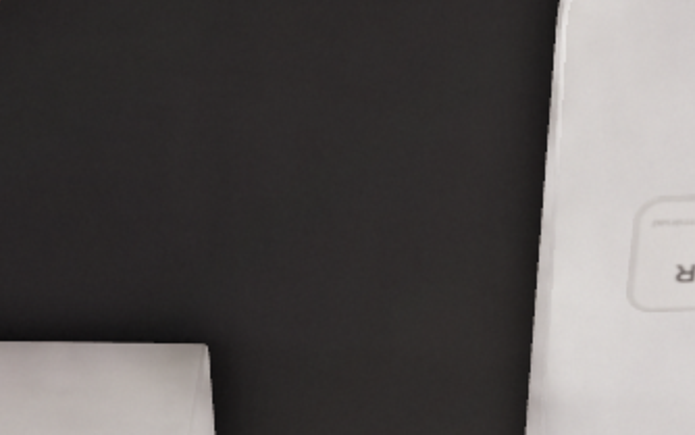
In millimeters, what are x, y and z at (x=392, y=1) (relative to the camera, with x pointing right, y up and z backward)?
(6, 29, -170)

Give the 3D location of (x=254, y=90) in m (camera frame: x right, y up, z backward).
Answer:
(-0.013, 0.017, -0.178)

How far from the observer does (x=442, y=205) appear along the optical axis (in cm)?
18.8

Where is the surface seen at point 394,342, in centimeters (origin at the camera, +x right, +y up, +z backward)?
(0.8, -2.0, -20.2)

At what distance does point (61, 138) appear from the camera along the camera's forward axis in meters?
0.182

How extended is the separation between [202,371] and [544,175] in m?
0.060

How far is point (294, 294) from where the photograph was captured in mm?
197

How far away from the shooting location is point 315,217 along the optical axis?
0.189m

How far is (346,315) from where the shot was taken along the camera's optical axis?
20.0 centimetres

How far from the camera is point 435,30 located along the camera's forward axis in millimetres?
172

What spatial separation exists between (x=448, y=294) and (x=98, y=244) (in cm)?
5.4

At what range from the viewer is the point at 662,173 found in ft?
0.575

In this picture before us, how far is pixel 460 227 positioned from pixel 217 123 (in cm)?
3.9

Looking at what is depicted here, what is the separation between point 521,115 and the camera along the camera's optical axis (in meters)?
0.179

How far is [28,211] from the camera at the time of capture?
0.622 ft
